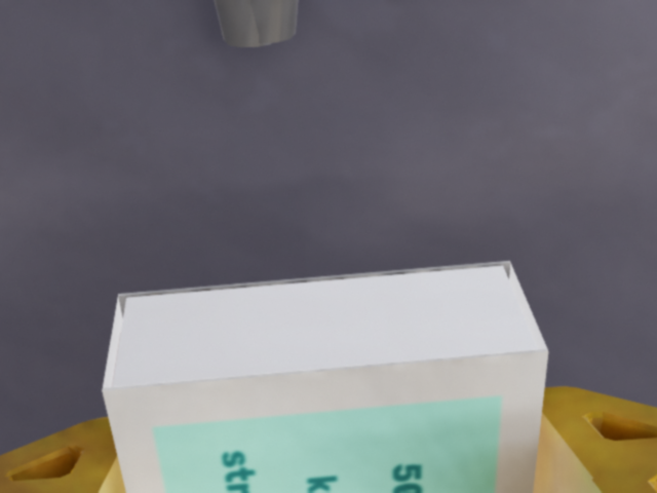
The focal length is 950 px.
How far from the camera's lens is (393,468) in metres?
0.083

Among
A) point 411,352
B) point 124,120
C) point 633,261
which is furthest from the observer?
point 633,261

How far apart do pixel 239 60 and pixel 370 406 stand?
0.054 m

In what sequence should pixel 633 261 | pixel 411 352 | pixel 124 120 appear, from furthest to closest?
pixel 633 261, pixel 124 120, pixel 411 352

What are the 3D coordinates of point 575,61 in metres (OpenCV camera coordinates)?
(0.030, -0.023, 0.117)

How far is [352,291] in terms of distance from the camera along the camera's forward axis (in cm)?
8.5

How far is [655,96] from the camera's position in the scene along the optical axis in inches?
4.75

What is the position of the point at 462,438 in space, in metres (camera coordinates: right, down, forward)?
(0.012, 0.016, 0.082)

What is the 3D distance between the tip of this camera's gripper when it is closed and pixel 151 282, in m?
0.047

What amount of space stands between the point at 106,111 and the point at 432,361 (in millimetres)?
60

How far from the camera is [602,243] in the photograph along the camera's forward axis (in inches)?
5.39

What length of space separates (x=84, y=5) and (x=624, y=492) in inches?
3.12

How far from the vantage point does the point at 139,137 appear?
121 mm

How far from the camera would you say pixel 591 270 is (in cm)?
13.9

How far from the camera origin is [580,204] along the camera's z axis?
133mm

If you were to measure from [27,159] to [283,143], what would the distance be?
3.3 centimetres

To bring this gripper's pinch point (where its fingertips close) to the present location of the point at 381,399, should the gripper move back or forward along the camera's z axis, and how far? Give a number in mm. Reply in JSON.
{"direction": "back", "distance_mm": 20}

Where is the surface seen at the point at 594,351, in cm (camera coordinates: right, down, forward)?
(4.2, 1.6, 14.9)

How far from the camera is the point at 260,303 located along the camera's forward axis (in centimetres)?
8.4

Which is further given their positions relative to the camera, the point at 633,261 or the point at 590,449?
the point at 633,261

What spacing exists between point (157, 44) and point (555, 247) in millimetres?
62

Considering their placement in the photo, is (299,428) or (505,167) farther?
(505,167)

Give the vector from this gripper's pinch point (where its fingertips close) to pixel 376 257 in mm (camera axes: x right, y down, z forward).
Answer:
(7, -18, 36)

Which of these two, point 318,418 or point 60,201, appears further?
point 60,201

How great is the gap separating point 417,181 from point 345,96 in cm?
1.5

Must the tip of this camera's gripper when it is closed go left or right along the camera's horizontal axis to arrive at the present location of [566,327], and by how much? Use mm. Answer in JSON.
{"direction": "right", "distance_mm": 37}

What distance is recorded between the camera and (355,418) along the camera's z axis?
0.261 ft
